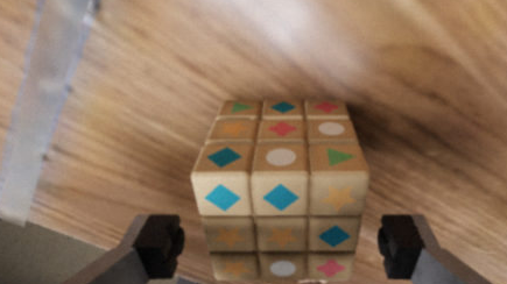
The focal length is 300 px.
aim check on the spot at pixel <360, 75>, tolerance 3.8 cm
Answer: No
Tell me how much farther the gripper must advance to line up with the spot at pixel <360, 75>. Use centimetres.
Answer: 4.5 cm along the approach axis.
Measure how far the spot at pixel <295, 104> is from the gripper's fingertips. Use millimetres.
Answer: Roughly 52 mm.
